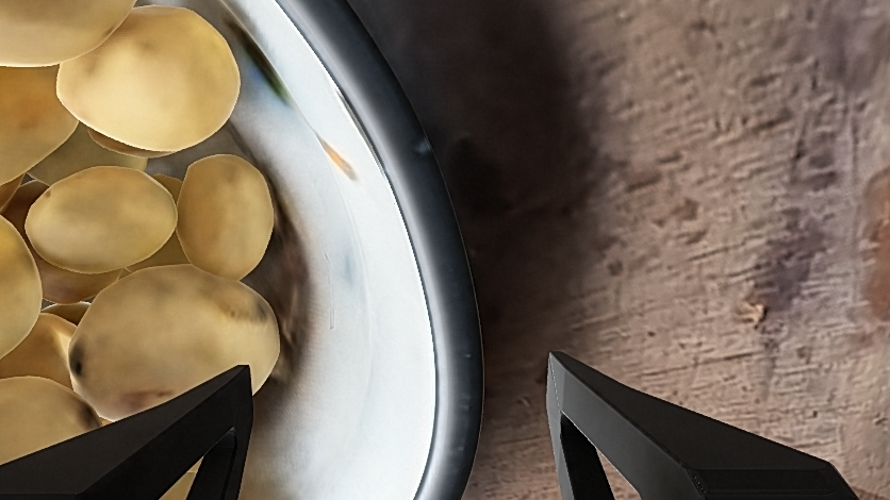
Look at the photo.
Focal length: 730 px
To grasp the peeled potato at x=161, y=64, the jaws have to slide left.
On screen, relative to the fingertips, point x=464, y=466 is lower.
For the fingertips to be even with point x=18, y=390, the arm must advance 73 millimeters.
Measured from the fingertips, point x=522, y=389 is 170 millimeters away.
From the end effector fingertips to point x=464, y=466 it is 131 millimeters.
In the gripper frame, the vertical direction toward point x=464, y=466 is down.
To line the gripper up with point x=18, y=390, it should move 131 millimeters left and 53 millimeters down.
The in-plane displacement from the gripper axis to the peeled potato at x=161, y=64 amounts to 73 millimeters left and 59 millimeters up.
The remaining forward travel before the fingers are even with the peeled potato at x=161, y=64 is 76 millimeters.
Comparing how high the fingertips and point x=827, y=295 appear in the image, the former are lower.
